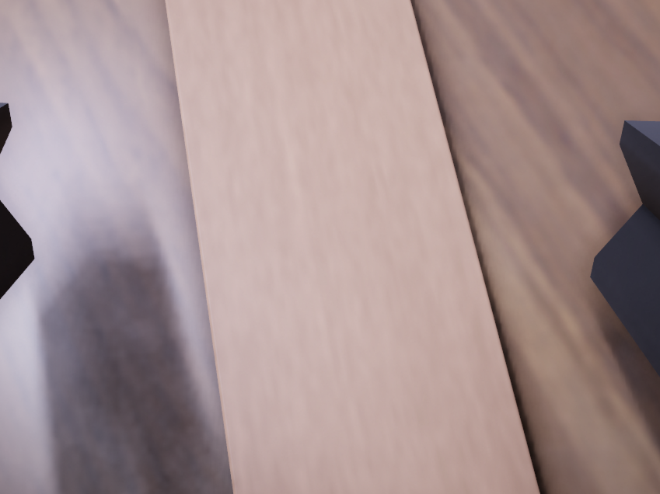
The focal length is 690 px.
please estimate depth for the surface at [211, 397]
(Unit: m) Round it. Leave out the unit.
0.10

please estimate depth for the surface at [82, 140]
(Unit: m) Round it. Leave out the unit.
0.11

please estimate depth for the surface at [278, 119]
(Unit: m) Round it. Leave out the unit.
0.10

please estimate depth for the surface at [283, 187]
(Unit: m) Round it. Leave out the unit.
0.10

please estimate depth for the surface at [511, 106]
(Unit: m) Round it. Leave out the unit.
0.12

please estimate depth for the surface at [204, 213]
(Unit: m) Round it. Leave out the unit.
0.10

